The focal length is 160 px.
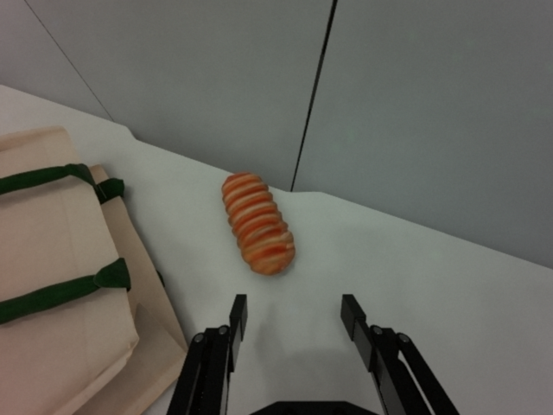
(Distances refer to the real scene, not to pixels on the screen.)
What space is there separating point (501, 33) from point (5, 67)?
2.562ft

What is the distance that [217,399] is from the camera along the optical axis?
0.054 m

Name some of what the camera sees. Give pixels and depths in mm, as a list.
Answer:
- orange ridged bread (266, 227): 182 mm
- cream handbag (40, 303): 102 mm

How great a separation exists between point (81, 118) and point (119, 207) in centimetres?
30.4

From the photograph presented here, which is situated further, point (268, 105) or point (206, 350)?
point (268, 105)

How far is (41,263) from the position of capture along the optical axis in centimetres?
13.0

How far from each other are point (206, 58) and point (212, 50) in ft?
0.043

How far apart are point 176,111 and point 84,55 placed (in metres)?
0.152

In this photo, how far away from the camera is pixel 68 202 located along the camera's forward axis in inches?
6.43

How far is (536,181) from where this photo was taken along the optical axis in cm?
15.8

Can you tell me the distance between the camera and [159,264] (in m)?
0.184

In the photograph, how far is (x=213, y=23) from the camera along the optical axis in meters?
0.159

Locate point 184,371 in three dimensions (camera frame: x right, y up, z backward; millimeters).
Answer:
(-35, -63, -61)

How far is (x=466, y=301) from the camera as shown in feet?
0.613

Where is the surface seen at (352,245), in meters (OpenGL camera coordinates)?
(0.103, -0.052, -0.216)

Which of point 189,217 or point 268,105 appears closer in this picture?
point 268,105

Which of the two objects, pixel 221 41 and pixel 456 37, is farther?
pixel 221 41

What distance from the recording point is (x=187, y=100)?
0.777 ft
